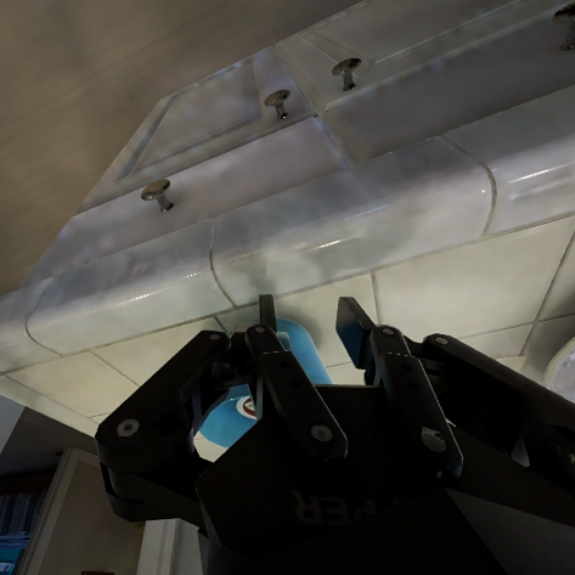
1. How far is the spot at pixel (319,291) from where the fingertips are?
36mm.
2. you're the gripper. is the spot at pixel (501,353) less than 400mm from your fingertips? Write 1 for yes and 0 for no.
1
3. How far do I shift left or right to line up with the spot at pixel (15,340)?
Left by 211mm.
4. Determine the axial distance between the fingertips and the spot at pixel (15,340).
42mm.
